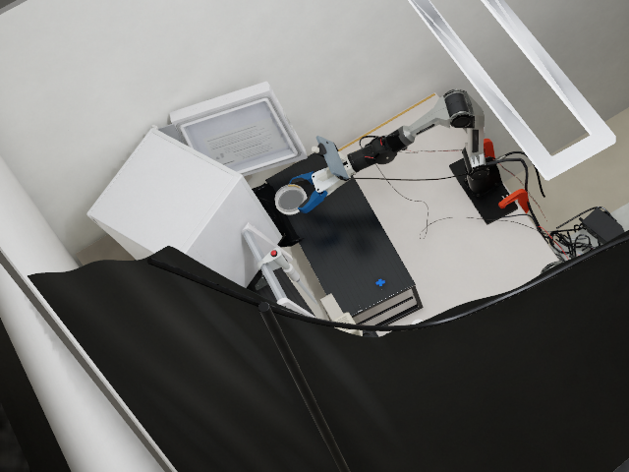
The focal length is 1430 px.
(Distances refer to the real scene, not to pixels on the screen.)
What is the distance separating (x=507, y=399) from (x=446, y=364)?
353 mm

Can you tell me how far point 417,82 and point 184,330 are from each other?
1.908 m

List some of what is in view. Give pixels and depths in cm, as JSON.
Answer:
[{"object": "petri dish lid", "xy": [283, 201], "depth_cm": 413.9}, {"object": "pipette controller", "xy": [273, 258], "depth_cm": 386.5}]

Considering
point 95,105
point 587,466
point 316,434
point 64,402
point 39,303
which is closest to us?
point 64,402

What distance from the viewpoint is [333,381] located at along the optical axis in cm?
311.1

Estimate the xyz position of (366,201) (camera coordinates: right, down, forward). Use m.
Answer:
(0.152, -0.103, 4.216)

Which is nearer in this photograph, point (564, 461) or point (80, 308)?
point (80, 308)

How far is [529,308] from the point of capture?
3.174 meters

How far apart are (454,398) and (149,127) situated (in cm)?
119.6

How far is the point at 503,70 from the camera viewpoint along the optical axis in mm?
4663

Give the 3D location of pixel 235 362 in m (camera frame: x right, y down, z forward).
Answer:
(-0.161, 0.257, 2.908)

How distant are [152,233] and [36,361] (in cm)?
158.2

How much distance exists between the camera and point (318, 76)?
4206mm

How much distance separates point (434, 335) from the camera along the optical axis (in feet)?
10.347

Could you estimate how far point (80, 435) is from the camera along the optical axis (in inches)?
89.45

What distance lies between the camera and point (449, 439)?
3.595 m

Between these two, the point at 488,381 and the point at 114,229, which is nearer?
the point at 488,381

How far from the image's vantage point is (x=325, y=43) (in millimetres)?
4113
